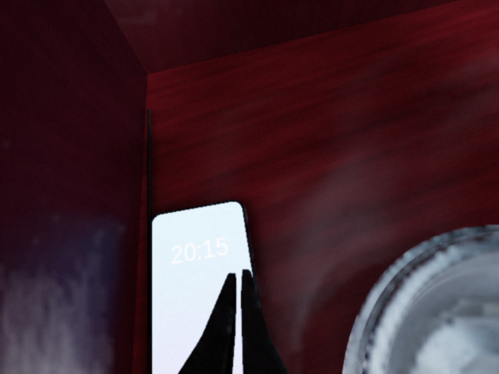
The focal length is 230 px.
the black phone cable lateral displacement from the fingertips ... Left by 0.09 m.
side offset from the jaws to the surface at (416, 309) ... Right by 0.10 m.
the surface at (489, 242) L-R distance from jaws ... Right by 0.12 m.
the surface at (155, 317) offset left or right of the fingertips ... Left by 0.06 m.
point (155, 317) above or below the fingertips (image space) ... Below.
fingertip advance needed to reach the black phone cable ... 0.16 m.
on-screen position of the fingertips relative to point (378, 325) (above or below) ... Above.
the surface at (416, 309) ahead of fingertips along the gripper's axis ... 0.01 m.
